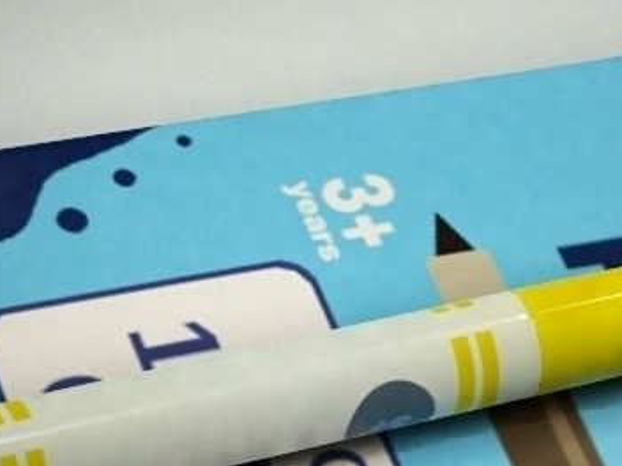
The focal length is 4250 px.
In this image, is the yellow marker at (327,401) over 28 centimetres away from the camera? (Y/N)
Y
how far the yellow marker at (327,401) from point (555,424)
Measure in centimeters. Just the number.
3.7
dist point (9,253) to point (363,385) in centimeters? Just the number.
5.6
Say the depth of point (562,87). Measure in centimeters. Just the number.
62.9
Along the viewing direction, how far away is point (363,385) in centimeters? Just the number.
56.9
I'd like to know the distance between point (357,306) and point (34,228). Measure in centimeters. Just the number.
4.6
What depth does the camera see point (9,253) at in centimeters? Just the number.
59.1
